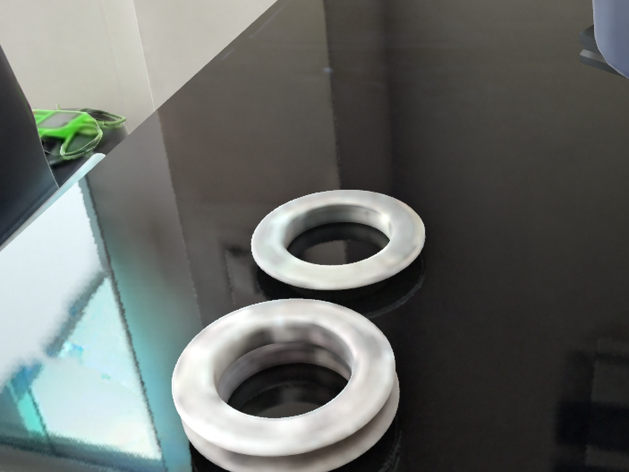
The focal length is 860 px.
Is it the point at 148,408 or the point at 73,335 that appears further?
the point at 73,335

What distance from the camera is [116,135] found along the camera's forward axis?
1.177m

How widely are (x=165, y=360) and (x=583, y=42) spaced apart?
0.631ft

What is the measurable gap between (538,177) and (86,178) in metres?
0.205

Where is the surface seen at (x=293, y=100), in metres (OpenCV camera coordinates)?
(-0.011, -0.071, 0.452)

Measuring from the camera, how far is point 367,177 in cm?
37.6

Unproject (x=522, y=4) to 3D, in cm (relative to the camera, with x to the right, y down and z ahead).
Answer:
(13.0, -14.4, 53.9)

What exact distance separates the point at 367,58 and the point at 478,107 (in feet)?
0.299

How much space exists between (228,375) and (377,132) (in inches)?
7.22

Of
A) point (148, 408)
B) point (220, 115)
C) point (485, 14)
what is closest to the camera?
point (148, 408)

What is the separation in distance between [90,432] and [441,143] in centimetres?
21.2

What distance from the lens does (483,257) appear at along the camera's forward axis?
1.046 ft

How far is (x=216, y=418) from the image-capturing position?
234 mm

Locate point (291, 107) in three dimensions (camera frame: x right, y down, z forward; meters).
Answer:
(-0.012, -0.066, 0.444)

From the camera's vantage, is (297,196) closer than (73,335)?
No

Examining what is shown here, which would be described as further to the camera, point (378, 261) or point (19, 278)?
point (19, 278)

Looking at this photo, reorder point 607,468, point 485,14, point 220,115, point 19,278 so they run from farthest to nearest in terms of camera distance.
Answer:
point 485,14 > point 220,115 > point 19,278 > point 607,468

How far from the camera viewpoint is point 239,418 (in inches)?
9.20

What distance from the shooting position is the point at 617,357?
0.268 m

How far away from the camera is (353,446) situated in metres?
0.235

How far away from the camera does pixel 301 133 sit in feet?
1.375

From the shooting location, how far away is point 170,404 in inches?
10.56

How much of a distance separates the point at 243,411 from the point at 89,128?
931mm
